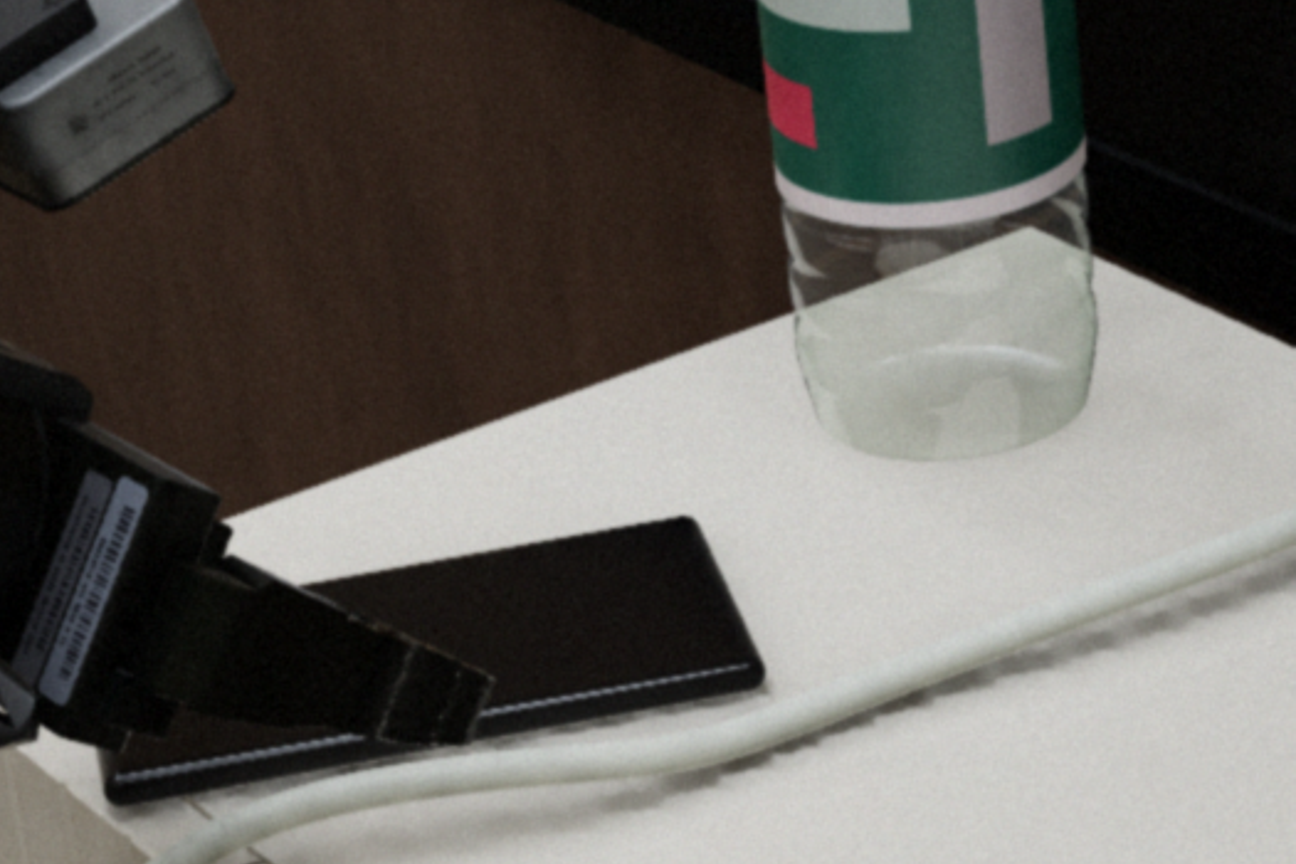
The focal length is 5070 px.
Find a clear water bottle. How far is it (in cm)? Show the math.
Location: (889, 181)
Edge pixels: (783, 201), (1085, 178)
Span in the image = √((1085 - 783)² + (201 - 178)²) = 303 px
Actual span ≈ 6.7 cm
Distance = focal length · actual span / span in the image = 5070 · 6.7 / 303 = 112.1 cm
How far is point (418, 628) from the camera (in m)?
1.073
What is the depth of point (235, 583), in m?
0.885
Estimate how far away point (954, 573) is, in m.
1.084
